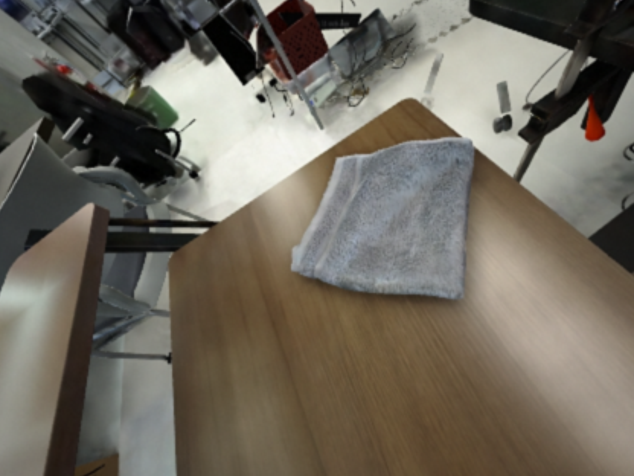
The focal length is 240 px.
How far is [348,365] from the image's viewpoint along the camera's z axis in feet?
0.75

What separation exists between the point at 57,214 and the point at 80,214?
0.55 meters

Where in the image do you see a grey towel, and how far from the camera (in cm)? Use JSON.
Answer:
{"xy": [410, 235], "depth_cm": 23.6}

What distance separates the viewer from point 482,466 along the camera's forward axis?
0.16 m

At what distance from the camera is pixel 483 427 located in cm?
17.1

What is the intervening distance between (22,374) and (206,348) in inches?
5.55

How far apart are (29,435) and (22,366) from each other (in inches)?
2.69

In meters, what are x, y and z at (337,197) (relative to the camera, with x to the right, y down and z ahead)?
(0.028, -0.050, 0.294)

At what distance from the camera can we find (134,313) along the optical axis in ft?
2.60

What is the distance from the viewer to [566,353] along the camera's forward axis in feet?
0.54

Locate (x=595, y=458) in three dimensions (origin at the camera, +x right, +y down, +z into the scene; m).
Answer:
(0.179, 0.141, 0.142)

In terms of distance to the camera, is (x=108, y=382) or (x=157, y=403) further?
(x=108, y=382)

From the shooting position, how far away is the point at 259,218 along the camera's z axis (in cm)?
35.9

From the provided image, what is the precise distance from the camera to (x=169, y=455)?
1.07m

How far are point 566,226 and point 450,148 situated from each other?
122 mm

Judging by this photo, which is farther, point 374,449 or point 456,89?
point 456,89

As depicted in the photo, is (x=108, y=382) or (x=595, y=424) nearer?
(x=595, y=424)

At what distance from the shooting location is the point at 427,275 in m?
0.21
